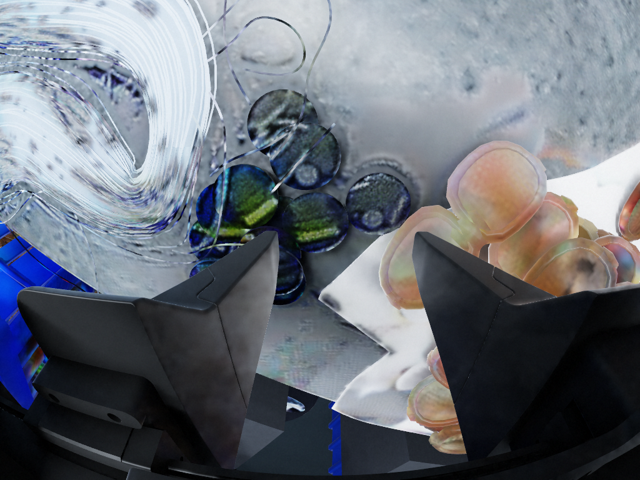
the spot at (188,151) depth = 5.6 inches
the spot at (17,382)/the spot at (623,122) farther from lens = the spot at (17,382)
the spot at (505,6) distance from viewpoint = 4.3 inches
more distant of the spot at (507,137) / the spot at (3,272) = the spot at (3,272)
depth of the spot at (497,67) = 4.9 inches
